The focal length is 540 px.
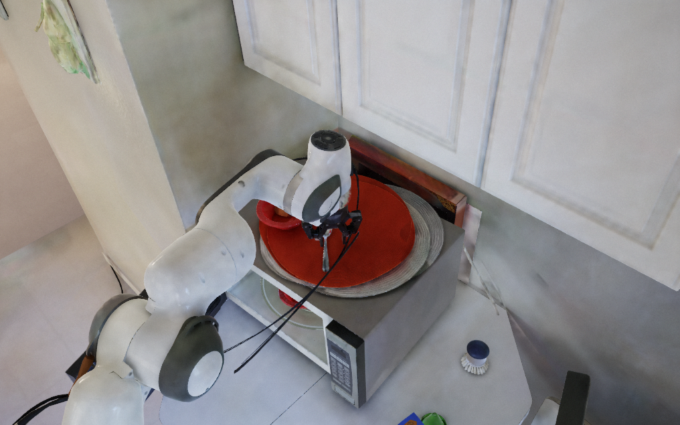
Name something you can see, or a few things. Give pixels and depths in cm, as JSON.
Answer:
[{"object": "dish scrub brush", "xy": [479, 354], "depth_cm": 140.2}, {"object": "microwave", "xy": [377, 331], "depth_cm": 122.6}, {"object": "grey place mat", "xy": [425, 208], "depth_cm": 147.0}, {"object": "grey woven placemat", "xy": [264, 252], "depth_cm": 136.9}]

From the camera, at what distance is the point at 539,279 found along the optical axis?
143.2 centimetres

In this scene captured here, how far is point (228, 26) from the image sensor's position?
49.89 inches

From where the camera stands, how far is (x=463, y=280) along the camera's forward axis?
5.473 ft

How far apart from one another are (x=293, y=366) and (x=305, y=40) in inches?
33.99

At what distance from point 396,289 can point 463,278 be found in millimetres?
458

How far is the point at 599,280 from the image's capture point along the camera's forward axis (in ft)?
4.223

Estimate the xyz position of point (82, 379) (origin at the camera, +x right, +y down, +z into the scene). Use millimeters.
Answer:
(-350, 227, 739)

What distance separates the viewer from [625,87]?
2.219 ft

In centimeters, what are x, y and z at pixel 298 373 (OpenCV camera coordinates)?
(-11.2, 43.5, 146.9)

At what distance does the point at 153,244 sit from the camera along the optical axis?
1.844 meters

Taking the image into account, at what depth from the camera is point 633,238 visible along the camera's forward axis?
2.576 ft

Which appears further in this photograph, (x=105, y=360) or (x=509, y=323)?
(x=509, y=323)

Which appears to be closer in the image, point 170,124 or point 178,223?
point 170,124

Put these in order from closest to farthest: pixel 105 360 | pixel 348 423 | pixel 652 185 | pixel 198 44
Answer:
1. pixel 652 185
2. pixel 105 360
3. pixel 198 44
4. pixel 348 423

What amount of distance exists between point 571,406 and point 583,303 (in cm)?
61.7

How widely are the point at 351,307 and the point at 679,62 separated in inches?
32.36

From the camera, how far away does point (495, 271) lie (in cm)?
154.3
